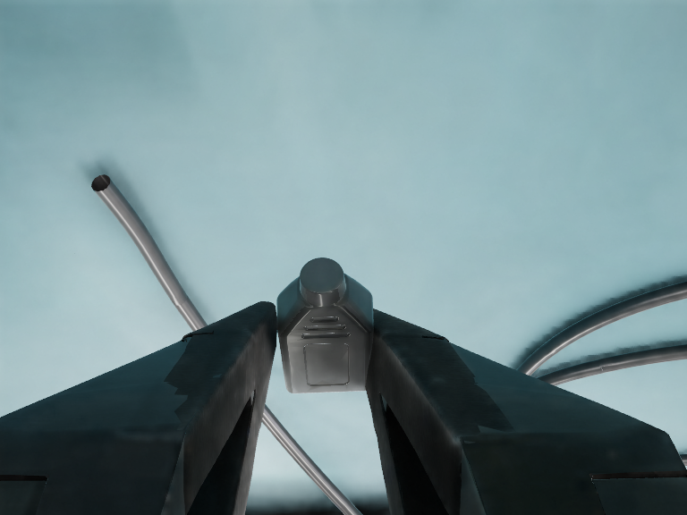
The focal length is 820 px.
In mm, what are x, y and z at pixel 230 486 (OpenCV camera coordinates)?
(-18, 37, 132)

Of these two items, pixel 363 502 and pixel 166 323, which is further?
pixel 363 502

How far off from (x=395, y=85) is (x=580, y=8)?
4.3 centimetres

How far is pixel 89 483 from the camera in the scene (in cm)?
8.6

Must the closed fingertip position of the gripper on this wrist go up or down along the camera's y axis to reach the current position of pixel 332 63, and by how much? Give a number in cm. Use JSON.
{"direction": "up", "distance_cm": 5.9}

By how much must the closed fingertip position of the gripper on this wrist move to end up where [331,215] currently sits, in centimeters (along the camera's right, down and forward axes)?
(0.0, -2.8, 6.0)

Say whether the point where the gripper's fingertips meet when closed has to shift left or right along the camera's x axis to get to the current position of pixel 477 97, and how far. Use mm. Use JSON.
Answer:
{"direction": "right", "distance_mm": 34}

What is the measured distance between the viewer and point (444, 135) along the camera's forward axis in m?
0.198

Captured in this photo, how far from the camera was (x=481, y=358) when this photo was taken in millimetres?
129

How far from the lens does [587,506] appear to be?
8.4cm

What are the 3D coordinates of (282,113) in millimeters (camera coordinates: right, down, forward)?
(-14, -34, 192)

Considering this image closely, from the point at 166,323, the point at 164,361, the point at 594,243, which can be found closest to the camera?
the point at 164,361

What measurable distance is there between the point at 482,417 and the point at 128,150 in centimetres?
13.3

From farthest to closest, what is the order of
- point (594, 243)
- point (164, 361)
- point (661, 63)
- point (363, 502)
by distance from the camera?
point (363, 502), point (594, 243), point (661, 63), point (164, 361)

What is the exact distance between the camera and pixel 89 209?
222mm

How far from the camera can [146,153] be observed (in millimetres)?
203

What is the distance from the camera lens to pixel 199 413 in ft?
0.327

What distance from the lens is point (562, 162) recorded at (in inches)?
8.12

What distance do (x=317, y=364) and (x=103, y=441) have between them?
0.221ft

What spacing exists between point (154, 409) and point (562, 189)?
14.5cm

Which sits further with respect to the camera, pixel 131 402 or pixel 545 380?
pixel 545 380

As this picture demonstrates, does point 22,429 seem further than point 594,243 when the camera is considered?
No

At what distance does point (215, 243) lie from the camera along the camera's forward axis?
0.235m

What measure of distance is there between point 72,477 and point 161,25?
4.36 inches

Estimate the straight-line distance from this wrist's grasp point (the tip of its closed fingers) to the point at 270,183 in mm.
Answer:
62

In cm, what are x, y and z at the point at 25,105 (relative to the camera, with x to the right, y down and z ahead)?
(-7.4, -3.5, 19.0)
